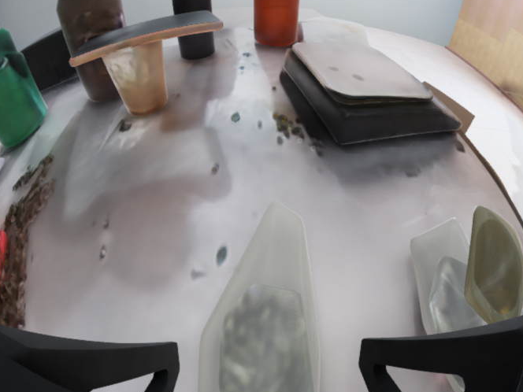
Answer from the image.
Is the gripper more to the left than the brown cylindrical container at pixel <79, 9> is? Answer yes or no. no
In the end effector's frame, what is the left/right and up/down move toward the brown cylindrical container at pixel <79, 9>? Move the gripper 21.2cm to the left and 29.7cm up.
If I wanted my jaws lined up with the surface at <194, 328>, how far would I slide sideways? Roughly 4.3cm to the left.
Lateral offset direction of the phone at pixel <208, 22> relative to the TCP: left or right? Left, I think.
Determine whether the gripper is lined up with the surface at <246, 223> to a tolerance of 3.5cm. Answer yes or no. no
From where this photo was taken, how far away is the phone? Estimated at 18.6cm.
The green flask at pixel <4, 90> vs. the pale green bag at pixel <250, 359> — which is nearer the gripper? The pale green bag — that one's closer.
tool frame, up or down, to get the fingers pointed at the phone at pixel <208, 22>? For pointing at the phone at pixel <208, 22>, the required vertical shift in the gripper's own frame is up.
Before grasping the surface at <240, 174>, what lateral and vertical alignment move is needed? You'd go 1.9cm to the left and 10.1cm up.
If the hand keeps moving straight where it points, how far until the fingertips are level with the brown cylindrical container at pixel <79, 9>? Still 4.8cm.
